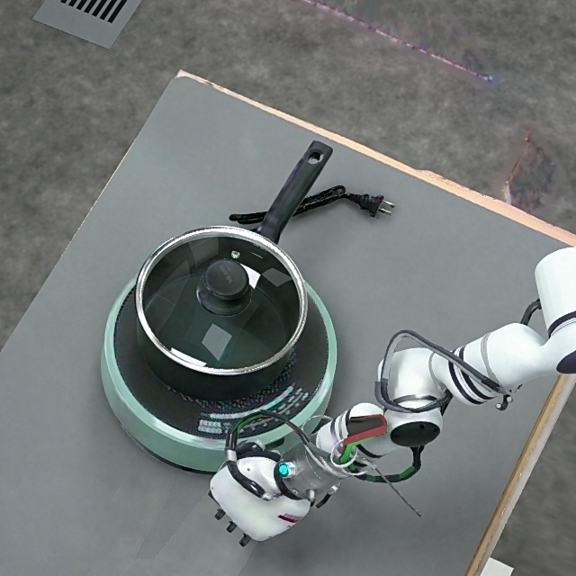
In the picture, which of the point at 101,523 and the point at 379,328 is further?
the point at 379,328

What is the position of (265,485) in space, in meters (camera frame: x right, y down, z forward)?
(-0.024, 0.207, 2.293)

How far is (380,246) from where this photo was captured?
2.704 meters

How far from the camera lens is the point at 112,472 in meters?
2.499

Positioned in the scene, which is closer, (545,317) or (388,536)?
(545,317)

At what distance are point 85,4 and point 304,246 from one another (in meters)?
1.281

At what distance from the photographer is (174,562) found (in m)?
2.448

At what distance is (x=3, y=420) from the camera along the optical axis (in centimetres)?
251.9

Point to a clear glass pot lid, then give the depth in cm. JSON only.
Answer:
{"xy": [190, 284], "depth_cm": 243.7}

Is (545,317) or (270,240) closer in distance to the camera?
(545,317)

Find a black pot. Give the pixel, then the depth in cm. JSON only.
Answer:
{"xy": [238, 390], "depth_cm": 245.3}

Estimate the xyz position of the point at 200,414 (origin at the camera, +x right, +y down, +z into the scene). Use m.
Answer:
(-0.099, 0.143, 2.472)

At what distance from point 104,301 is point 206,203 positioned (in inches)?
7.51

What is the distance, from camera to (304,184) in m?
2.536

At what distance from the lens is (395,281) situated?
2.679 metres

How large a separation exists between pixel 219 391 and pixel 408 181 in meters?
0.460

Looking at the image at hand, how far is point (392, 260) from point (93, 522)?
1.682 ft

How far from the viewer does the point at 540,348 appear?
206.1cm

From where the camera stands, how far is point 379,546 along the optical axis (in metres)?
2.486
